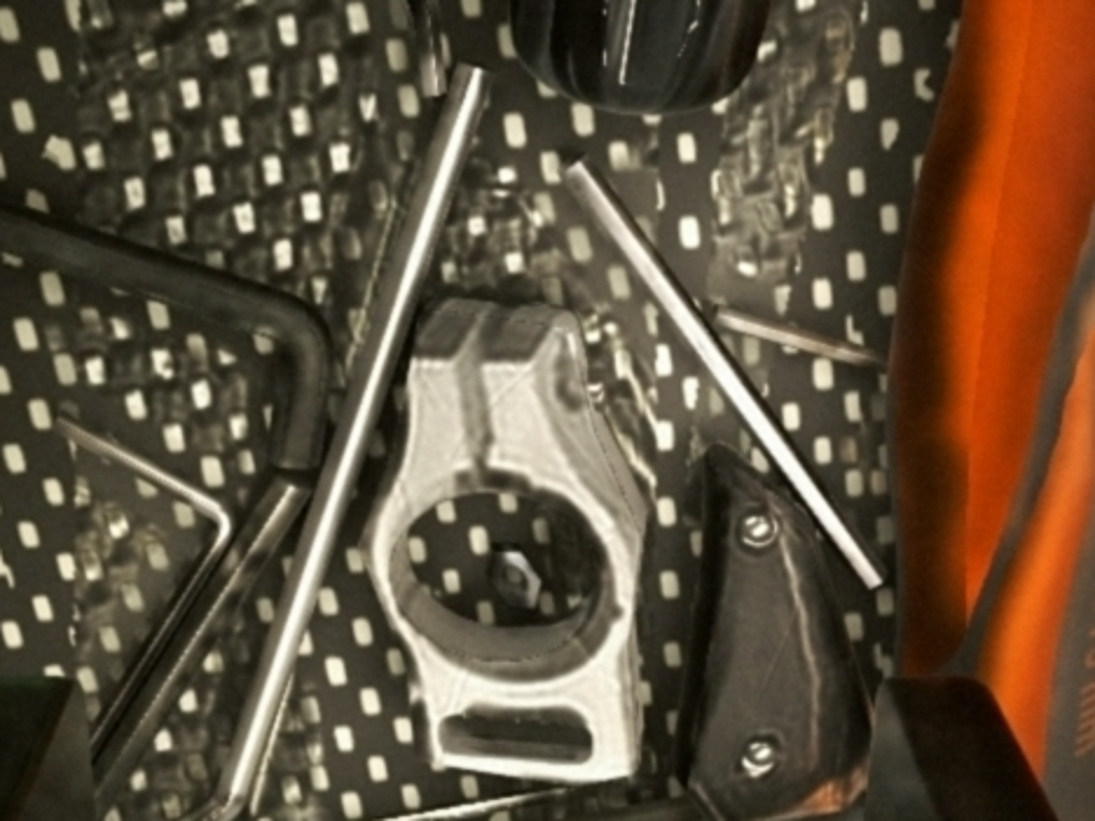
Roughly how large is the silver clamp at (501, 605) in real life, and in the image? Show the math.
True size ≈ 5.4 cm
Endpoints: (498, 773), (507, 298)
Apparent size = √((507 − 498)² + (773 − 298)²) = 475 px
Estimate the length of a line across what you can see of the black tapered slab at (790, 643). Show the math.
True size ≈ 1.9 cm
Endpoints: (687, 633), (853, 650)
Apparent size = √((853 − 687)² + (650 − 633)²) = 167 px
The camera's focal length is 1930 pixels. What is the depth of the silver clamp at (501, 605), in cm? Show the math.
Depth = focal length × true size ÷ apparent size = 1930 × 5.4 ÷ 475 = 21.9 cm
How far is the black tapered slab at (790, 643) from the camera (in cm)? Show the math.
Depth = focal length × true size ÷ apparent size = 1930 × 1.9 ÷ 167 = 22.0 cm
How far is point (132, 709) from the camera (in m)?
0.227
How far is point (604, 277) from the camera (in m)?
0.213
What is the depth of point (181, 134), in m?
0.204
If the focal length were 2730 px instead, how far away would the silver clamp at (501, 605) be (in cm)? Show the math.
Depth = focal length × true size ÷ apparent size = 2730 × 5.4 ÷ 475 = 31.0 cm
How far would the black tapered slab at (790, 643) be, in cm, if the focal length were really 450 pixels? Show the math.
Depth = focal length × true size ÷ apparent size = 450 × 1.9 ÷ 167 = 5.1 cm
